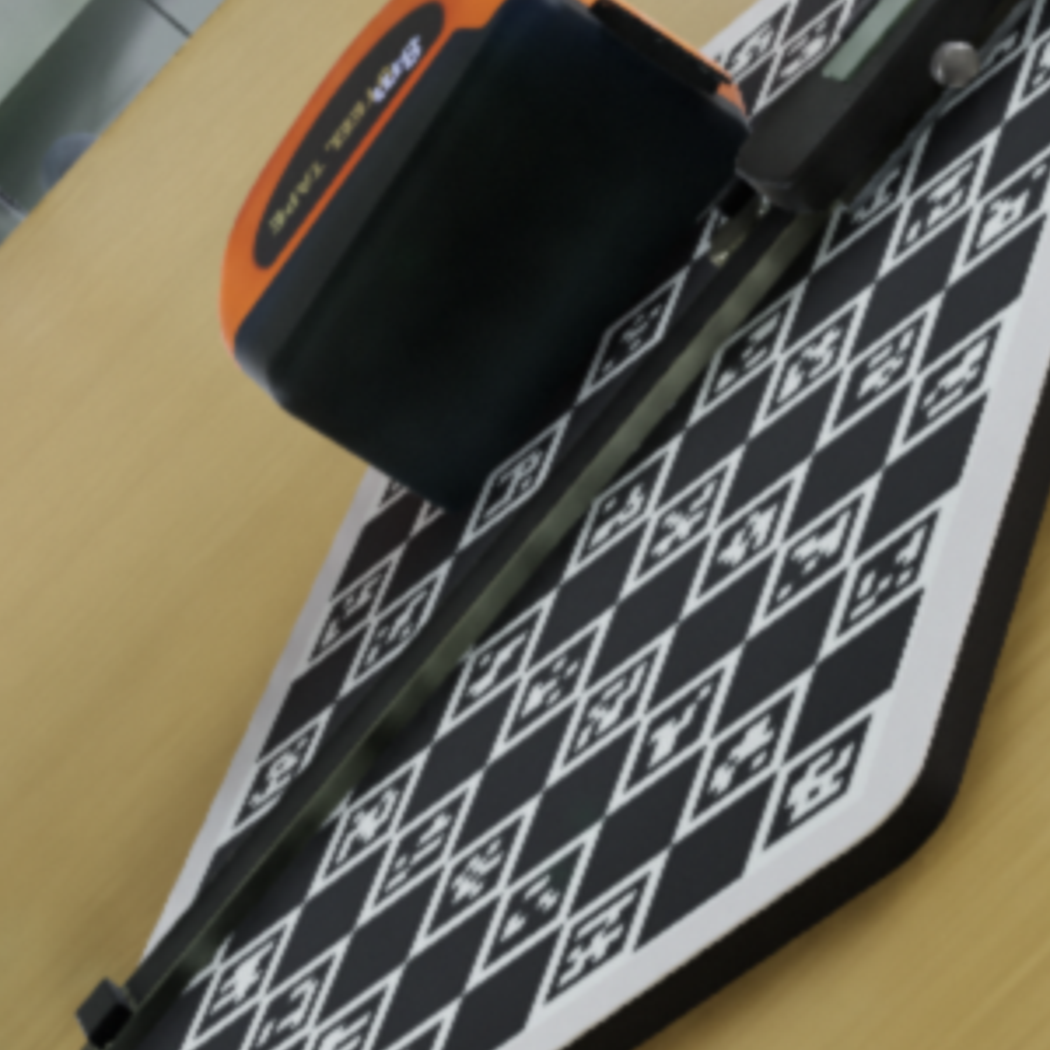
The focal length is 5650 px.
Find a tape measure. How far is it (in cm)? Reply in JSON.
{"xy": [491, 229], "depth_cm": 85.1}
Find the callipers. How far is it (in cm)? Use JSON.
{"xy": [880, 120], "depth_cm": 79.9}
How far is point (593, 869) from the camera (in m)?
0.703
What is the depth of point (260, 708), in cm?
87.6
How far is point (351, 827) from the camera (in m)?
0.795
